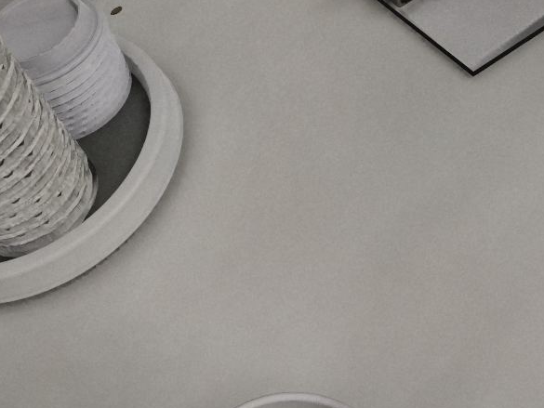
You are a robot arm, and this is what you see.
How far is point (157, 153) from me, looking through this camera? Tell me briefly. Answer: 489 millimetres from the camera.
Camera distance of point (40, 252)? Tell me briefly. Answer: Roughly 462 millimetres.
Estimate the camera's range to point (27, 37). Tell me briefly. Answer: Depth: 506 millimetres.
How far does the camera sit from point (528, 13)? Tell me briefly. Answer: 520 millimetres, roughly.
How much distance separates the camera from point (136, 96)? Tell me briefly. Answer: Depth: 540 millimetres.
